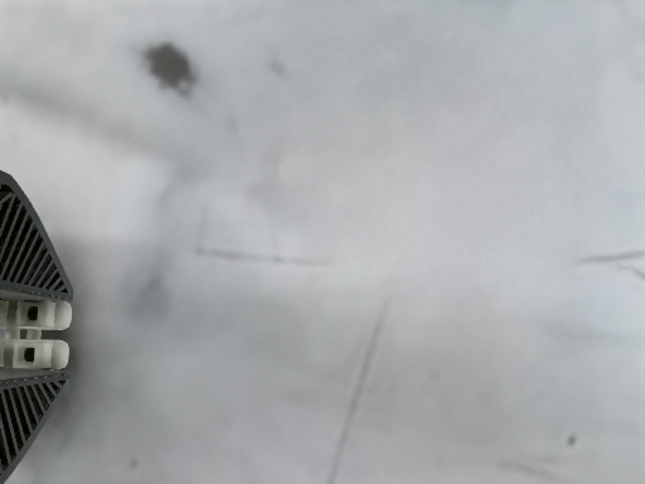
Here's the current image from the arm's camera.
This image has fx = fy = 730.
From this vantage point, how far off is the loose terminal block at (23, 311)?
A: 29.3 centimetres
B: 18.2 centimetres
B
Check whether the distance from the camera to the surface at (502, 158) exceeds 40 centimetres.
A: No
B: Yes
A
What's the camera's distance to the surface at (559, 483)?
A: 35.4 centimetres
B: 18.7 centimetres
B
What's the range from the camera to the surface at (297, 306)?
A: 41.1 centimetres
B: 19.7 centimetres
B
